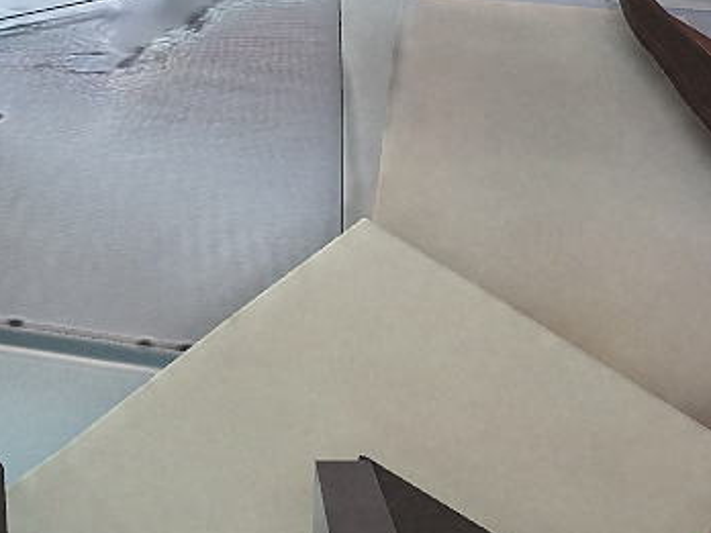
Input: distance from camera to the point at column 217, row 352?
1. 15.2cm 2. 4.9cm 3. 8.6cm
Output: 1.
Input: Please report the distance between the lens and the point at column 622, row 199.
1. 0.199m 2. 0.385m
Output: 1.
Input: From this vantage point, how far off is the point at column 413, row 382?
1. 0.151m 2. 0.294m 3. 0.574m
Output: 1.
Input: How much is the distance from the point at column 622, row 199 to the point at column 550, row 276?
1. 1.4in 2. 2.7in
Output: 1.
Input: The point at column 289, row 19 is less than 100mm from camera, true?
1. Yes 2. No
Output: 2.
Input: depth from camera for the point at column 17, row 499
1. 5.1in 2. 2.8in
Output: 1.
